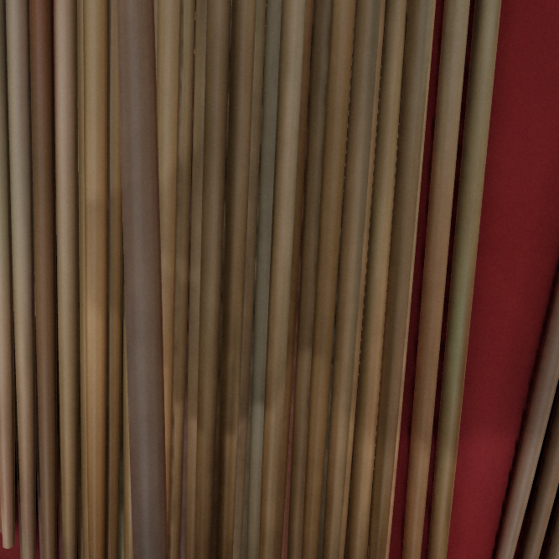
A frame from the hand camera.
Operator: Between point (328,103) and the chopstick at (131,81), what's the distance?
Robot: 8.5 cm
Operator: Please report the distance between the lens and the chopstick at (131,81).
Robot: 6.8 cm
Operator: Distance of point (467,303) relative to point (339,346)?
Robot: 5.3 cm
